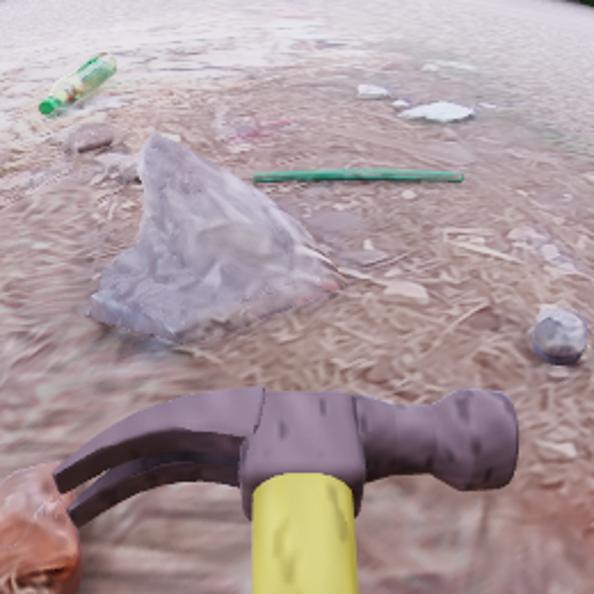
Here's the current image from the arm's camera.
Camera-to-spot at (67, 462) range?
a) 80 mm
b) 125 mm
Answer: b
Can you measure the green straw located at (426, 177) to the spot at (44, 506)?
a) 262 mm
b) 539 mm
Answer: b
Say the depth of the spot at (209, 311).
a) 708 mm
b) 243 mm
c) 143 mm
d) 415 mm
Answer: d
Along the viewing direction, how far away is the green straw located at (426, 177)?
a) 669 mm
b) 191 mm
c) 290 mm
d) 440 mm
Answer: a
